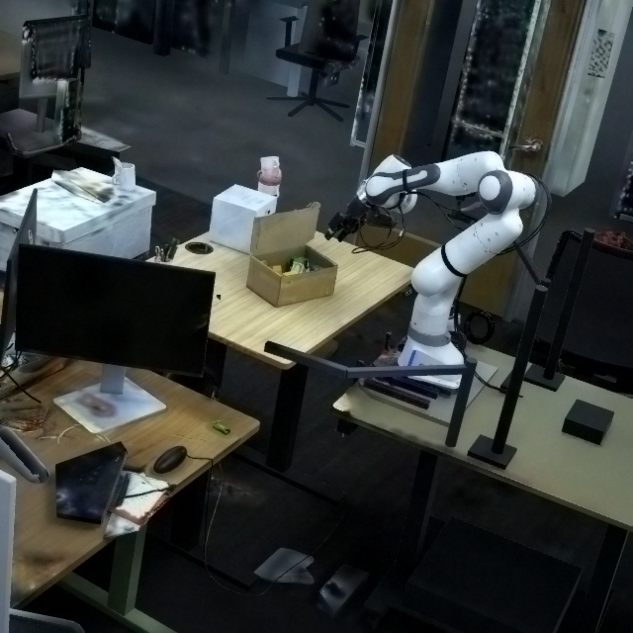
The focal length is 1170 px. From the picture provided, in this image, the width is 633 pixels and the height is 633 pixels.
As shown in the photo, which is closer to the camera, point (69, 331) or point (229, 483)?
point (69, 331)

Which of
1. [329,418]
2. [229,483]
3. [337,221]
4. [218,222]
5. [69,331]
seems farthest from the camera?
[329,418]

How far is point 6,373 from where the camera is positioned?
3.339 m

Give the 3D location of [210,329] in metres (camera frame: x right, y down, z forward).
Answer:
(-0.311, 0.039, 3.416)

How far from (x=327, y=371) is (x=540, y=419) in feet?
2.663

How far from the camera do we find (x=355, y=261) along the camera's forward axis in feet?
13.172

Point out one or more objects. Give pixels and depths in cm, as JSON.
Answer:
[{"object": "brown cardboard box", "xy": [275, 235], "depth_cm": 368.5}, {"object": "desk monitor", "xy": [113, 318], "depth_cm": 320.7}, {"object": "papers", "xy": [133, 483], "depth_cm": 305.6}]

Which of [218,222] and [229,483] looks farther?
[229,483]

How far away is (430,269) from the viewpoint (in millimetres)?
3383

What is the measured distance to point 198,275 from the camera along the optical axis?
3139mm

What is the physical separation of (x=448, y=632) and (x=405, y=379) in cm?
81.9

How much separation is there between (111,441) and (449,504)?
1.688 m

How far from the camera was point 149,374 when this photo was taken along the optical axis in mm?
3560

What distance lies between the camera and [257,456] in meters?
4.491

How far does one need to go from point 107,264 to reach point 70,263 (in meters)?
0.098

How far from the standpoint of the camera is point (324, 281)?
3.692m

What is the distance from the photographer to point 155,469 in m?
3.101

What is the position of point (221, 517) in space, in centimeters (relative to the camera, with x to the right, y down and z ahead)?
(-34.0, 71.8, 416.8)
